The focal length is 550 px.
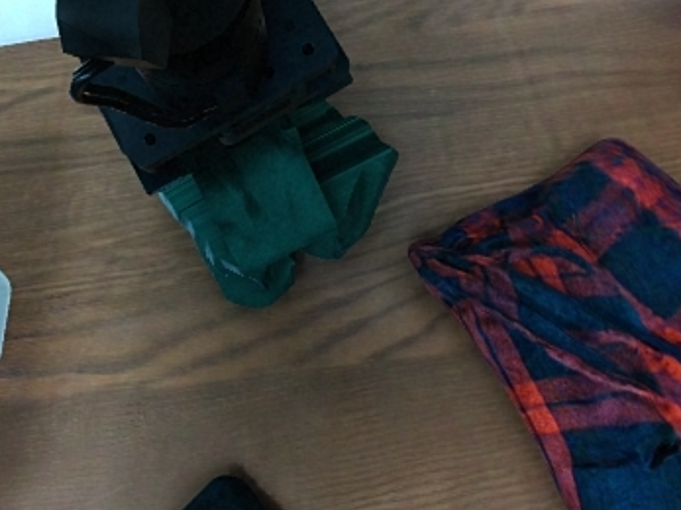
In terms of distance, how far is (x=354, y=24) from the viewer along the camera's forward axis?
0.500 m

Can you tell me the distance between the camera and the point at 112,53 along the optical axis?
141 millimetres

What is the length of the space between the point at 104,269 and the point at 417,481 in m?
0.255

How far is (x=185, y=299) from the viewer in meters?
0.371

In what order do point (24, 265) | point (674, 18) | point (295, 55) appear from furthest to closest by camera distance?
point (674, 18) → point (24, 265) → point (295, 55)

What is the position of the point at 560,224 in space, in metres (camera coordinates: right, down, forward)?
(0.135, -0.018, 0.361)

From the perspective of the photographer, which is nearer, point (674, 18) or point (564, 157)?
point (564, 157)

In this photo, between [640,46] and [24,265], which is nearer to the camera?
[24,265]

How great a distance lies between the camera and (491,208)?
38.5cm

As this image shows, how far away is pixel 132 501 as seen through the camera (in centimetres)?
30.7

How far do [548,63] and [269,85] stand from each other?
0.310 meters

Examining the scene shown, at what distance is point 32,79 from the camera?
1.569 feet

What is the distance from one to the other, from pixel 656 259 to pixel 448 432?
0.157 metres

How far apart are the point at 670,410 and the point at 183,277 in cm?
29.7

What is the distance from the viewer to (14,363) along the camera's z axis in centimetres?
34.8

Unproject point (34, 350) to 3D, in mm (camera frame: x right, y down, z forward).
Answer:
(-210, 65, 353)

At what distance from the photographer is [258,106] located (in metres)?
0.245

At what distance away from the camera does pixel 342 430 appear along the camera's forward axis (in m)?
0.329

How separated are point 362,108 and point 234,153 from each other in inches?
6.24

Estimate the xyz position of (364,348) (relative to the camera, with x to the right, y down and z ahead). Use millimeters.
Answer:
(14, 60, 354)

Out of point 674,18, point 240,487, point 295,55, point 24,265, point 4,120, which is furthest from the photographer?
point 674,18

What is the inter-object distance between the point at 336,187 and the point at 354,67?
0.173 meters

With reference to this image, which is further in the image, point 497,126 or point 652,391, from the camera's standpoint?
point 497,126
